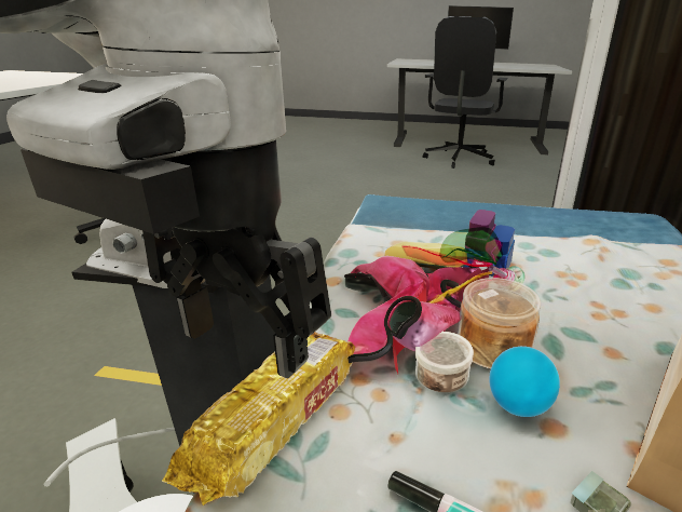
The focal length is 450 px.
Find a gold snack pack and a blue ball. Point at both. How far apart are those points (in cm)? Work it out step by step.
Gold snack pack: pixel (256, 413), depth ~ 34.9 cm
Blue ball: pixel (521, 369), depth ~ 38.9 cm
Gap in the image plane ~ 22.0 cm
Depth gap = 38.9 - 34.9 = 4.0 cm
Total distance = sqrt(gap in the image plane**2 + depth gap**2) = sqrt(22.0**2 + 4.0**2) = 22.4 cm
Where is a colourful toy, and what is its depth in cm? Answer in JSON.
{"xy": [461, 247], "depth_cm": 51.4}
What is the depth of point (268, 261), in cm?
27.7
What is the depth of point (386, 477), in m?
0.357
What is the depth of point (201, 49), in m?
0.208
